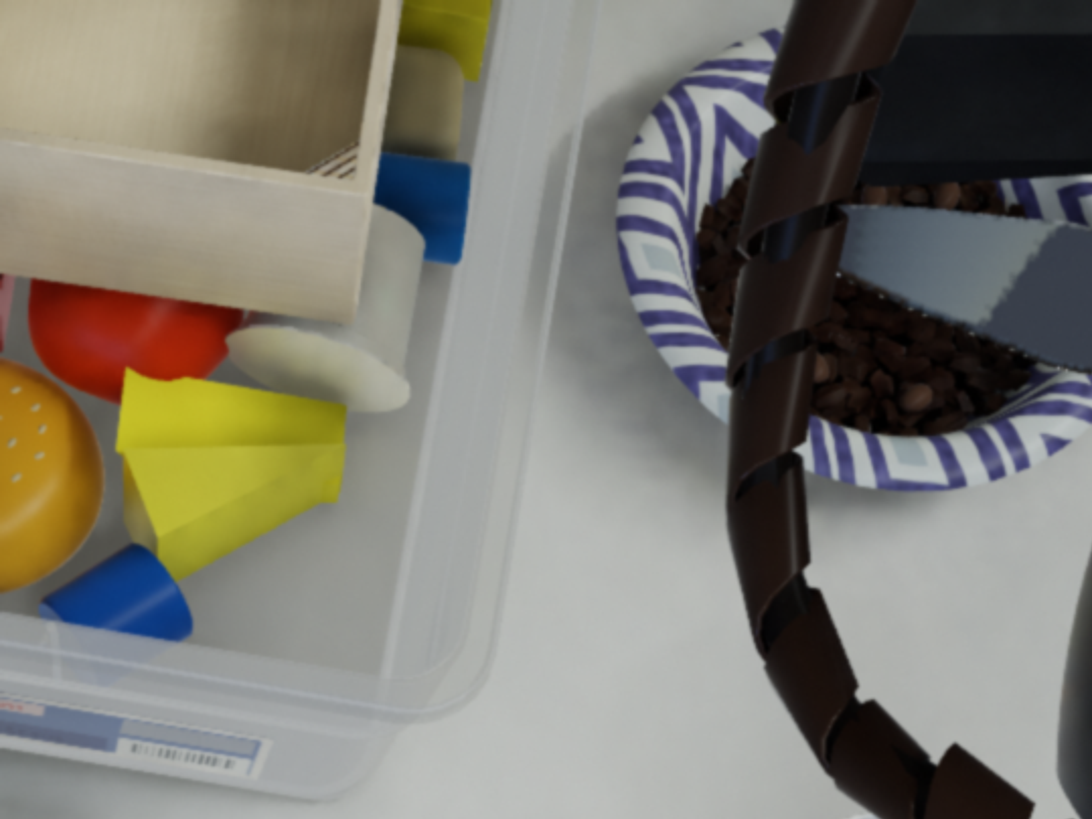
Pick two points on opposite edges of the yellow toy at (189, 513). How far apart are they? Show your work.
Actual size ≈ 4.8 cm
Edge pixels: (123, 515), (303, 511)
Apparent size = √((303 - 123)² + (515 - 511)²) = 180 px
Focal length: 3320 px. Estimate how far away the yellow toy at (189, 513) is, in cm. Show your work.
Distance from the camera = focal length × actual size / apparent size = 3320 × 4.8 / 180 = 88.5 cm
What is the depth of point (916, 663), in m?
0.909
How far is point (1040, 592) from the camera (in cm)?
92.5
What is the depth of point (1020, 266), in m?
0.918
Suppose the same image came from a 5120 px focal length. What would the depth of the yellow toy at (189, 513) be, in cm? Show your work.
Distance from the camera = focal length × actual size / apparent size = 5120 × 4.8 / 180 = 136.5 cm
